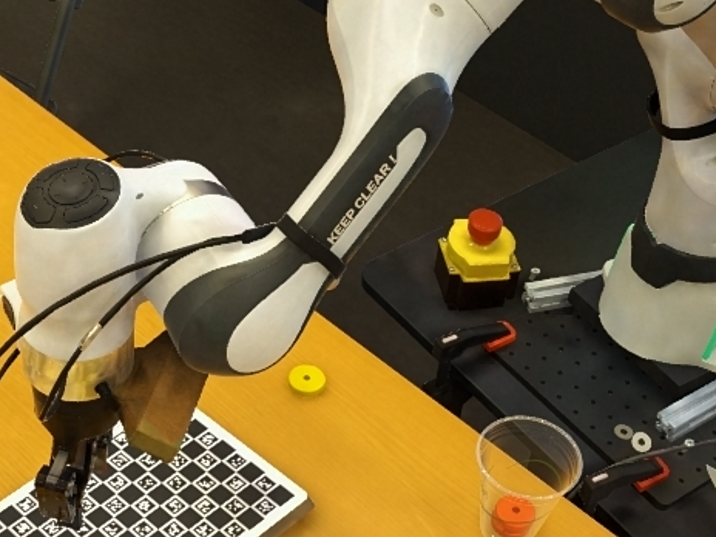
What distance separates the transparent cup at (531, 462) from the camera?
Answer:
1.32 metres.
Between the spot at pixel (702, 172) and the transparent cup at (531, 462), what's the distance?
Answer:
0.32 metres.
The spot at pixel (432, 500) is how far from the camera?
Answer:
1.35 metres.
